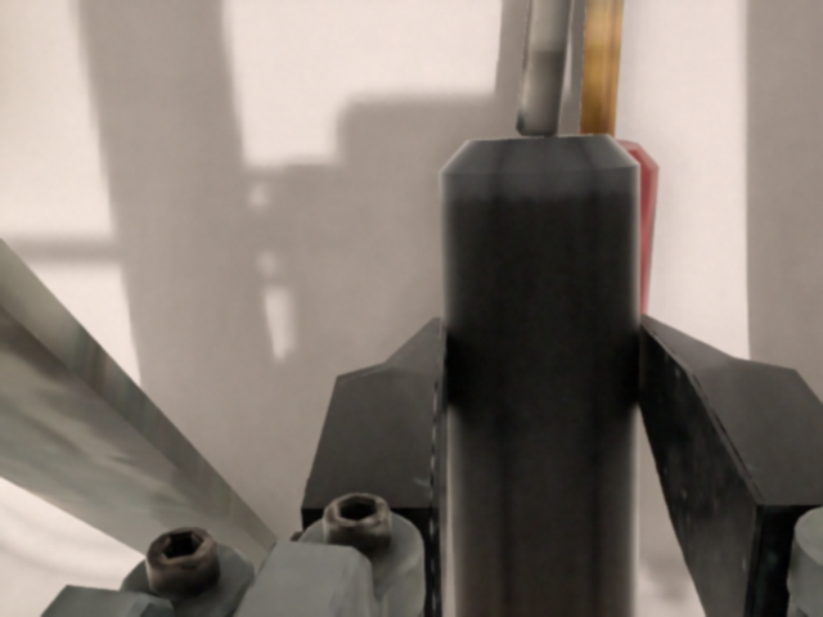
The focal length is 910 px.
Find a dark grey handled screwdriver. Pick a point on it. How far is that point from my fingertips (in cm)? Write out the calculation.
Where the fingertips would meet: pixel (536, 332), depth ≈ 13.6 cm
Dark grey handled screwdriver: pixel (548, 246), depth ≈ 11.3 cm
Forward = object depth - fingertip depth = 11.3 - 13.6 = -2.3 cm
Right of the fingertips ≈ -0.2 cm
Down from the fingertips ≈ -1.1 cm
Distance = sqrt(forward^2 + right^2 + down^2) = sqrt((-2.3)^2 + (-0.2)^2 + (-1.1)^2) = 2.6 cm
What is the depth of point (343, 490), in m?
0.080
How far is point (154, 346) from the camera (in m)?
0.182
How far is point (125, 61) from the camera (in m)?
0.165
